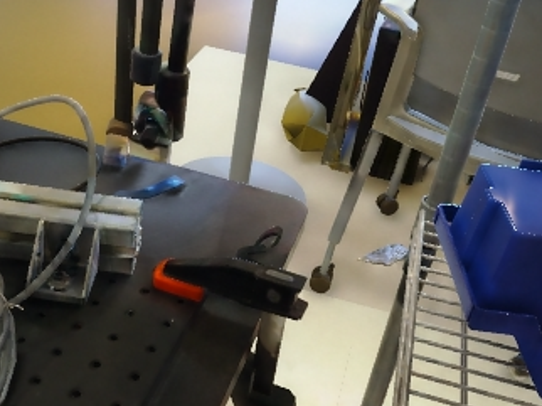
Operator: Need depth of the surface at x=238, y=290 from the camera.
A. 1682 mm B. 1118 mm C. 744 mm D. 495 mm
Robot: D
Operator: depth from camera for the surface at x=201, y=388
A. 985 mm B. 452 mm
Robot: B
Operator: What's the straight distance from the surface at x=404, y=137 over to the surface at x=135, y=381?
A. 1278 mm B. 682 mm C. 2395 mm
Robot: A
